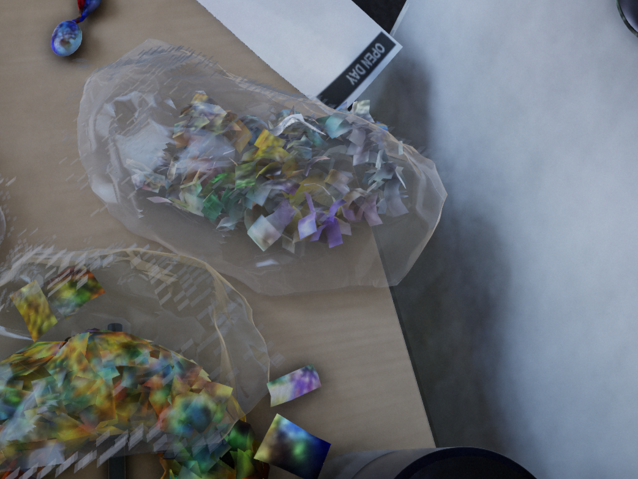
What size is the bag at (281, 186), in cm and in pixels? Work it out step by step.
Real size: about 23.5 cm
Edges: (77, 127), (433, 231)
Apparent size = sqrt((433 - 77)^2 + (231 - 127)^2) = 371 px
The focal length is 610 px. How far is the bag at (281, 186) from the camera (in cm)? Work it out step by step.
Depth = focal length * real size / apparent size = 610 * 23.5 / 371 = 38.6 cm
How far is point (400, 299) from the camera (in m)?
0.646
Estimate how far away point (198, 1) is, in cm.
45.0
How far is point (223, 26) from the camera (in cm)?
45.1
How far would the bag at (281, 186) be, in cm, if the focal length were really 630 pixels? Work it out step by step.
Depth = focal length * real size / apparent size = 630 * 23.5 / 371 = 39.9 cm
